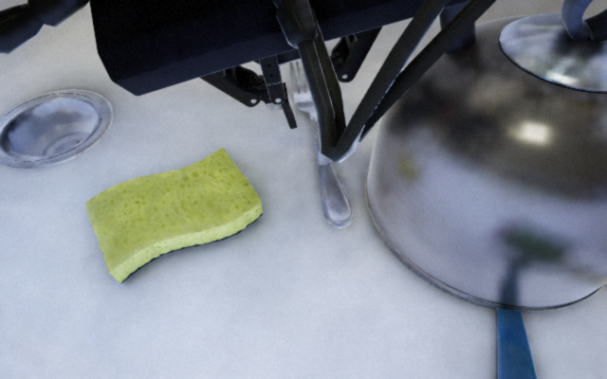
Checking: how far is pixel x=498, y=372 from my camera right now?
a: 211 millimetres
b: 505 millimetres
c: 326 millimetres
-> a
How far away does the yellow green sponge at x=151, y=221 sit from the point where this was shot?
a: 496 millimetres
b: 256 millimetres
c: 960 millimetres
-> b
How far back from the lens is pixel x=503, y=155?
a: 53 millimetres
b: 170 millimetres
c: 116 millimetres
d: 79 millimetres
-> b
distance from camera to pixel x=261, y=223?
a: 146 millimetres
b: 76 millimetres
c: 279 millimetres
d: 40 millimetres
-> c
